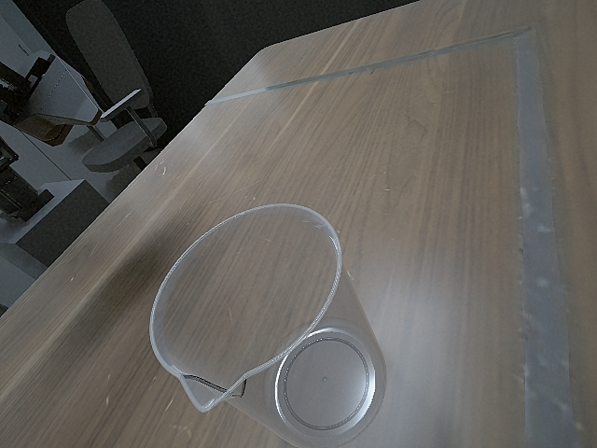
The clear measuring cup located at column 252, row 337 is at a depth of 18.4 cm.
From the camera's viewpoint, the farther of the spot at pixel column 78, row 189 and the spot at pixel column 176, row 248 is the spot at pixel column 78, row 189.
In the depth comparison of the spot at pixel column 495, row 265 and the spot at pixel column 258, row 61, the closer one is the spot at pixel column 495, row 265.
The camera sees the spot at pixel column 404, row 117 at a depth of 33.5 cm.
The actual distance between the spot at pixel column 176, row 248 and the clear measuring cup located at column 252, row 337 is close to 17.2 cm.
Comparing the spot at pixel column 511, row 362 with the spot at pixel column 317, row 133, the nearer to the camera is the spot at pixel column 511, row 362.
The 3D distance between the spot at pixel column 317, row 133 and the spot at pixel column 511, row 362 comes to 28.3 cm.
